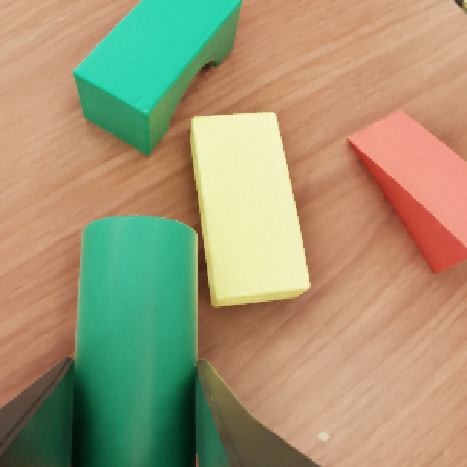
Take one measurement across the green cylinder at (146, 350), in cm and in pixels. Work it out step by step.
True span ~ 2.8 cm
Edge pixels: (75, 349), (197, 351)
Span in pixels = sqrt((197 - 75)**2 + (351 - 349)**2) = 122 px
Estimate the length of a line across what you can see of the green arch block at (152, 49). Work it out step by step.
True span ~ 3.1 cm
Edge pixels: (118, 23), (191, 79)
Span in pixels = sqrt((191 - 118)**2 + (79 - 23)**2) = 92 px
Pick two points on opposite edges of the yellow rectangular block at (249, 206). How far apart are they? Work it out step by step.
True span ~ 2.9 cm
Edge pixels: (200, 213), (293, 200)
Span in pixels = sqrt((293 - 200)**2 + (213 - 200)**2) = 94 px
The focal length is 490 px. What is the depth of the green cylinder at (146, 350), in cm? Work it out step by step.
Distance = focal length * true span / span in pixels = 490 * 2.8 / 122 = 11.2 cm
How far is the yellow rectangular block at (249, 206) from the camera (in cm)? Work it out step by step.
Distance = focal length * true span / span in pixels = 490 * 2.9 / 94 = 15.1 cm
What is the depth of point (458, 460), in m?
0.132
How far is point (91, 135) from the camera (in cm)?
17.3
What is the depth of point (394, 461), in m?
0.133
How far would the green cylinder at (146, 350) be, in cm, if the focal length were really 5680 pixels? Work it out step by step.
Distance = focal length * true span / span in pixels = 5680 * 2.8 / 122 = 130.4 cm
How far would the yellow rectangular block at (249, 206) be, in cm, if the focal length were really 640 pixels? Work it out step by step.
Distance = focal length * true span / span in pixels = 640 * 2.9 / 94 = 19.7 cm
